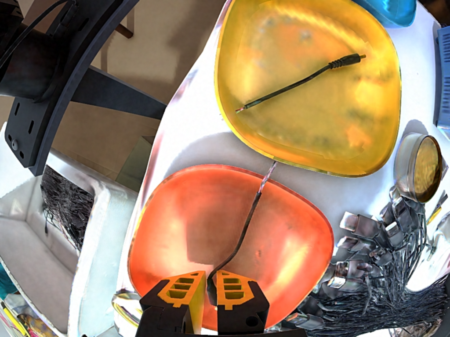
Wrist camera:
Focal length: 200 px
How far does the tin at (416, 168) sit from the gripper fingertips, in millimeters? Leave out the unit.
216

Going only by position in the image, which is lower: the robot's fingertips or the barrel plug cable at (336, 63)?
the robot's fingertips

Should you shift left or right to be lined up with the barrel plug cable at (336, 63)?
right

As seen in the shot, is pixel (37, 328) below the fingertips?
yes

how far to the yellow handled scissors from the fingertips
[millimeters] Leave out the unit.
113

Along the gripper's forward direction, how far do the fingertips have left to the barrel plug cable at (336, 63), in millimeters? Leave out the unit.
12

